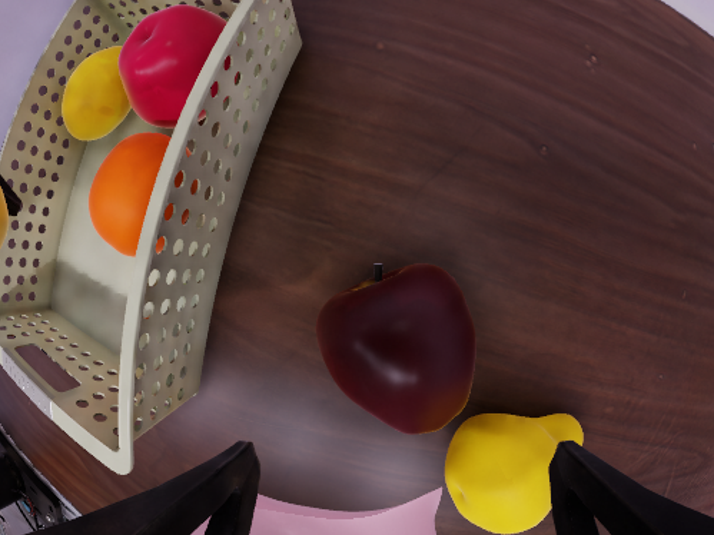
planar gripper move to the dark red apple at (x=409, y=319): 0.1 in right; 1.0 in up
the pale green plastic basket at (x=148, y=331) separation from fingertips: 5.0 in
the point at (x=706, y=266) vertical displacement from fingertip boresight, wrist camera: 0.8 in up
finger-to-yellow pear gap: 2.7 in
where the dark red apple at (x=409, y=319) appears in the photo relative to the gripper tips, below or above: above
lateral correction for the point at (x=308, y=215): 2.3 in left
